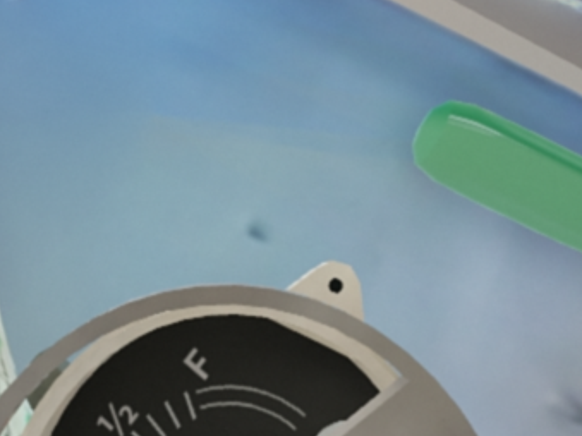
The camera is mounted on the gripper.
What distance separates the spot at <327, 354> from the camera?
5.7 inches
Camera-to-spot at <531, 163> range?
6.4 inches
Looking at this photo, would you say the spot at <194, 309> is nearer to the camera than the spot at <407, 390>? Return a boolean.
False
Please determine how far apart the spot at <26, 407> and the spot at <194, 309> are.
2.2 inches
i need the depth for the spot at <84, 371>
5.0 inches
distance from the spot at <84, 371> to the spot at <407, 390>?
2.6 inches
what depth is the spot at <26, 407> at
5.9 inches
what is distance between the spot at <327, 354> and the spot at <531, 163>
2.8 inches
